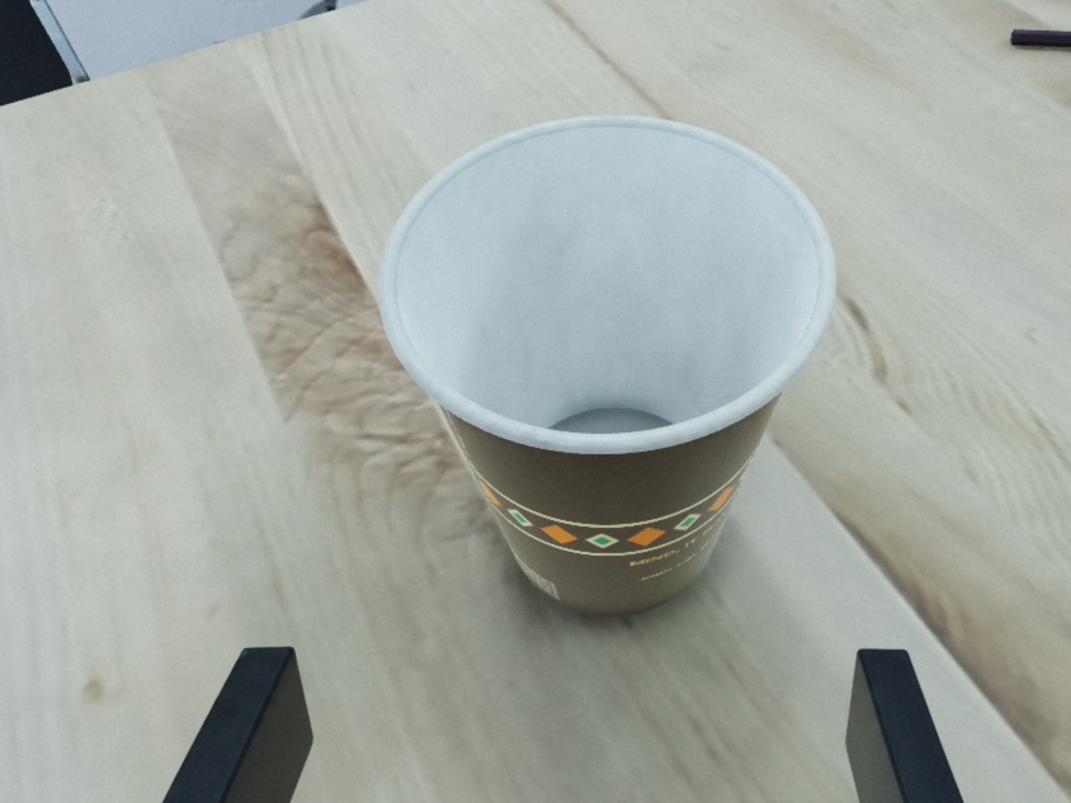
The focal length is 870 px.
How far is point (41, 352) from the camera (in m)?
0.293
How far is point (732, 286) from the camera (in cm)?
21.2
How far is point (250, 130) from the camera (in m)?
0.370
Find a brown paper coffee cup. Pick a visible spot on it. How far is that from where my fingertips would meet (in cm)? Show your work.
Where the fingertips would meet: pixel (582, 628), depth: about 14.9 cm
Brown paper coffee cup: pixel (638, 245), depth: about 22.1 cm
Ahead = object depth - fingertip depth = 22.1 - 14.9 = 7.2 cm
Right of the fingertips: about 1.0 cm
Down from the fingertips: about -7.1 cm
Total distance = sqrt(ahead^2 + right^2 + down^2) = sqrt(7.2^2 + 1.0^2 + (-7.1)^2) = 10.2 cm
